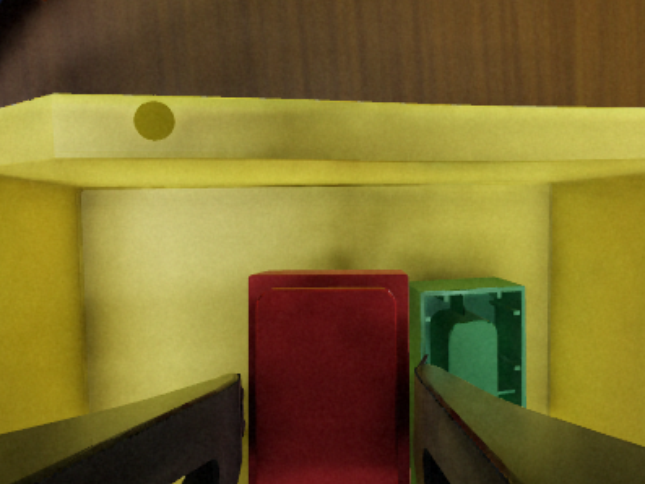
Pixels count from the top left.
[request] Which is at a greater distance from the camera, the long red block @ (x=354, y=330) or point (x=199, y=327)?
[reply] Point (x=199, y=327) is further away.
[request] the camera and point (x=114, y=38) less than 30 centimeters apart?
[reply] yep
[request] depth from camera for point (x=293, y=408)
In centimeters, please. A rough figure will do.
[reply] It's 10 centimeters away.
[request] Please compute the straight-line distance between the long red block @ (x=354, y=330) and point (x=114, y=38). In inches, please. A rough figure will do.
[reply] About 4 inches.
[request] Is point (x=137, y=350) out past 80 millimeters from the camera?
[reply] yep
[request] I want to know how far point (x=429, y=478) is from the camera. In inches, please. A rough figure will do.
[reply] Its depth is about 3 inches.
